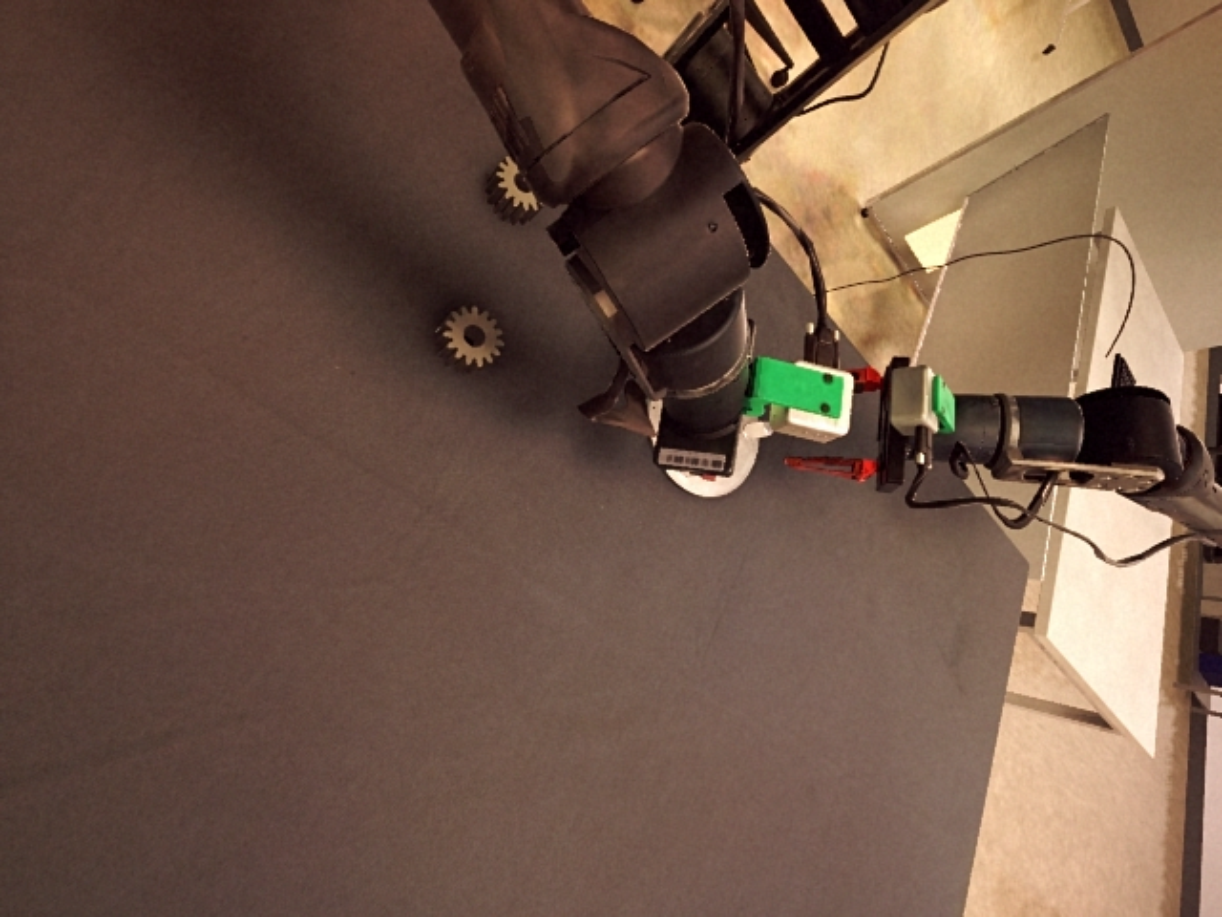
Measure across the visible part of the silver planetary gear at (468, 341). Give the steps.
True span ≈ 4.0 cm
Edges: (446, 319), (490, 362)
Span in the image = sqrt((490 - 446)^2 + (362 - 319)^2) = 62 px
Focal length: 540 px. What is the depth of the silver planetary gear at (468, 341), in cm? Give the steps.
Depth = focal length * true span / span in the image = 540 * 4.0 / 62 = 34.8 cm
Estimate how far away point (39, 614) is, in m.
0.266
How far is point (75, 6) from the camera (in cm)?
29.3
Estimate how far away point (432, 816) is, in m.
0.355
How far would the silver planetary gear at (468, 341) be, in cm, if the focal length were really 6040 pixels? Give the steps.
Depth = focal length * true span / span in the image = 6040 * 4.0 / 62 = 389.7 cm
